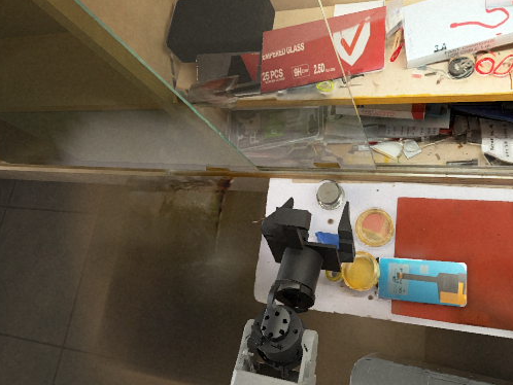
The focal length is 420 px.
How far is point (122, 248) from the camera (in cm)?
171.5
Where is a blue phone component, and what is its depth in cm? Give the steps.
Location: (439, 286)
Edge pixels: (421, 302), (424, 260)
Size in pixels = sqrt((424 - 421)^2 + (302 - 260)^2) = 42 px
True size: about 6.6 cm
Depth = focal length * true size / size in pixels = 420 * 6.6 / 42 = 66.0 cm
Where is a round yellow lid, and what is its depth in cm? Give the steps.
Location: (376, 222)
Edge pixels: (354, 228), (394, 228)
Size in pixels = 394 - 354 = 40 px
True size: about 6.9 cm
Depth = focal length * true size / size in pixels = 420 * 6.9 / 40 = 72.5 cm
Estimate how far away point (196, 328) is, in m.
1.51
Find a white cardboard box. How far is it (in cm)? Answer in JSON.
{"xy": [467, 32], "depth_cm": 51.5}
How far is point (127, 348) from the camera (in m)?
1.57
